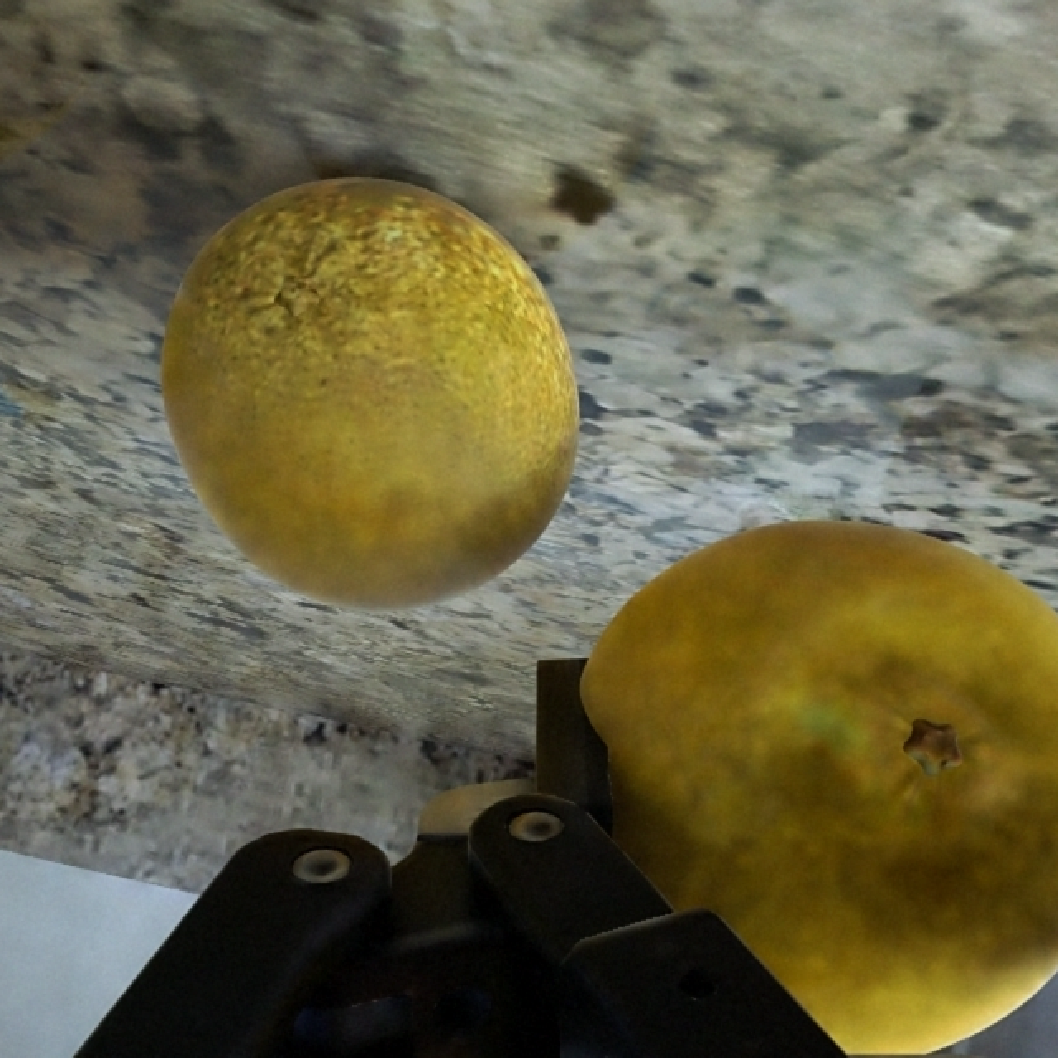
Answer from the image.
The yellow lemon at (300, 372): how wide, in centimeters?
The true width of the yellow lemon at (300, 372) is 5.0 centimeters.

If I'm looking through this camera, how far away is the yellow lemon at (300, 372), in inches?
Seen from the camera, the yellow lemon at (300, 372) lies at a depth of 5.9 inches.

